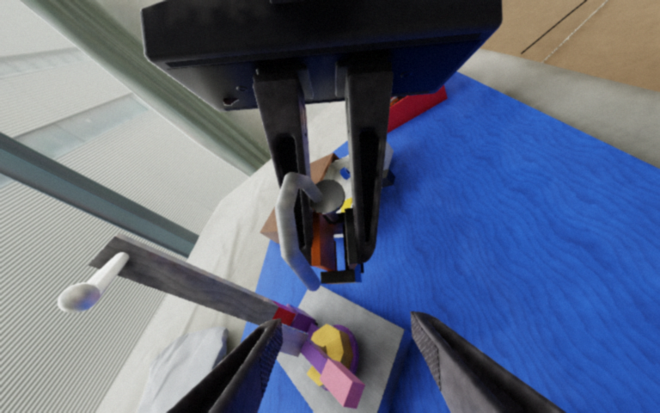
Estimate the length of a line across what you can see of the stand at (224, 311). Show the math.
Real span ≈ 24.0 cm
Edge pixels: (93, 258), (397, 381)
Span in pixels = √((397 - 93)² + (381 - 258)²) = 328 px
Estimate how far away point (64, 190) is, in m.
1.018
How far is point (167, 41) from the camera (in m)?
0.071
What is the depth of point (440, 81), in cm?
10.0
